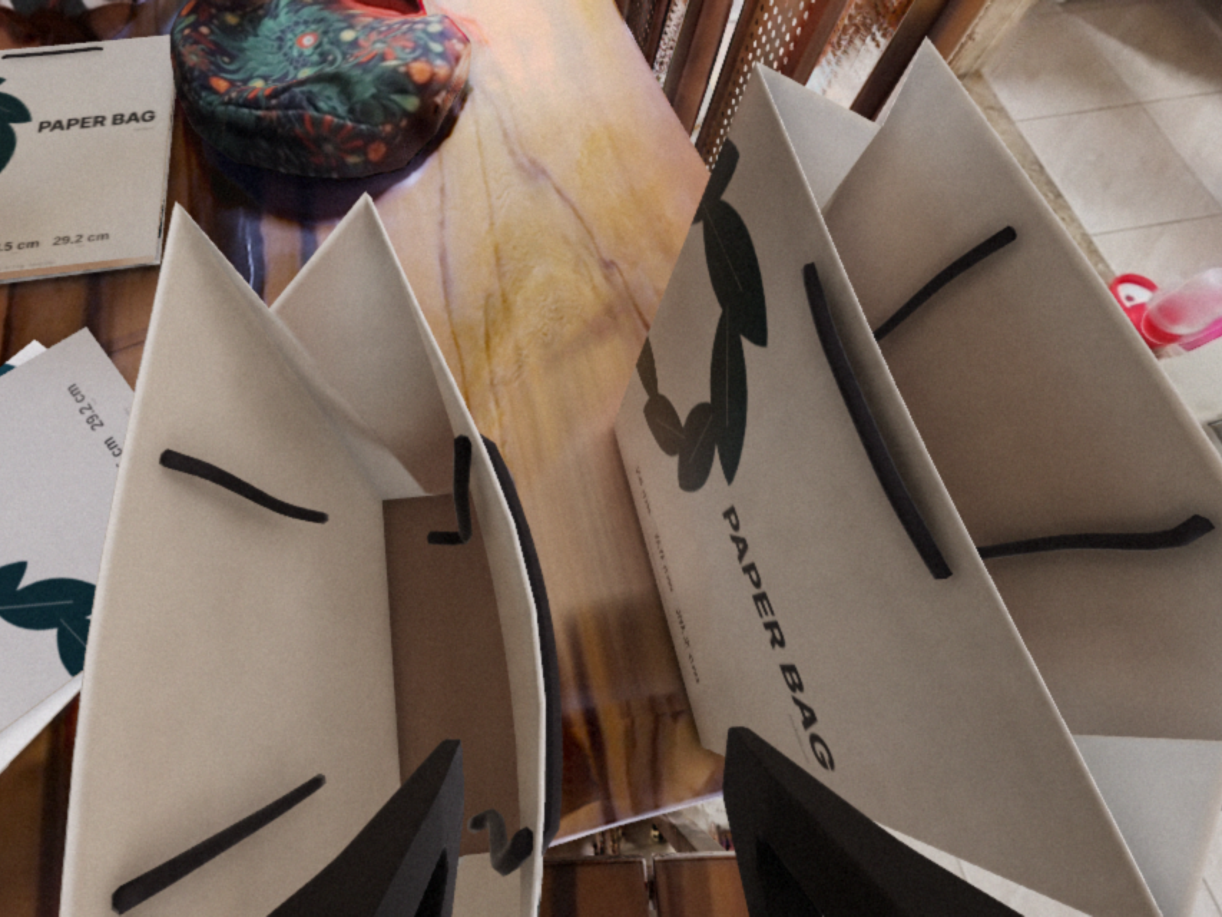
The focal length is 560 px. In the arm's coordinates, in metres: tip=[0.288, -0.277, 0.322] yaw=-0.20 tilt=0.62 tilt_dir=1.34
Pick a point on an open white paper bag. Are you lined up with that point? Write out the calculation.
Open white paper bag: pixel (1020, 581)
Where the gripper would land if lowered vertically: (552, 686)
Gap right in the picture: about 0.165 m
Gap up in the picture: about 0.045 m
Picture right, in the arm's axes = (cos(yaw), sin(yaw)) = (cos(-0.20), sin(-0.20)) = (0.980, -0.199)
Picture up, in the arm's axes = (-sin(yaw), cos(yaw)) = (0.199, 0.980)
Move = gap right * picture right + gap up * picture up = 0.165 * (0.980, -0.199) + 0.045 * (0.199, 0.980) = (0.171, 0.011) m
Target = tip + move = (0.288, -0.277) + (0.171, 0.011) = (0.459, -0.266) m
Distance to move = sqrt(0.171^2 + 0.011^2) = 0.171 m
Lined up (within 0.02 m)? 0.171 >= 0.02, so no
